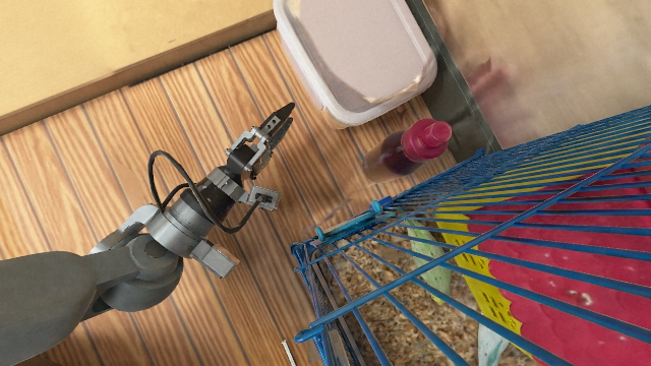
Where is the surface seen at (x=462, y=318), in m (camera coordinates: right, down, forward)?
(0.249, 0.247, 0.517)

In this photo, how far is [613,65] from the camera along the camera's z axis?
28.0cm

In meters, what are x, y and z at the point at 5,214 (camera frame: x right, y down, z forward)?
(-0.534, 0.052, 0.474)

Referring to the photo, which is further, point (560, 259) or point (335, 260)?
point (335, 260)

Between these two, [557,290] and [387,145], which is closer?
[557,290]

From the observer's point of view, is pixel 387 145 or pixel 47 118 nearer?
pixel 387 145

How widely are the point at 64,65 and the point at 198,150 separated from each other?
24.6 centimetres

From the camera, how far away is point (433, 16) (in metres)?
0.46

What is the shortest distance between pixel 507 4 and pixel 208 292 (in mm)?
608

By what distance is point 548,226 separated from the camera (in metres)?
0.12

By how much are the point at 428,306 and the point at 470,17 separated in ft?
1.54

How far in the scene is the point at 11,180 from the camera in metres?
0.48

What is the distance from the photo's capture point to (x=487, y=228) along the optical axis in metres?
0.20

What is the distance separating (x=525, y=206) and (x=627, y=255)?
0.12 m

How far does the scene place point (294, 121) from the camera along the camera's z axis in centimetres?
53.9

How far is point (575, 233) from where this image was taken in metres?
0.18

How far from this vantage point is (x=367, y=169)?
1.645 feet

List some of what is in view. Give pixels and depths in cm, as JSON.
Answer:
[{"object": "blue wire cage", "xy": [327, 340], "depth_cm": 10.9}]
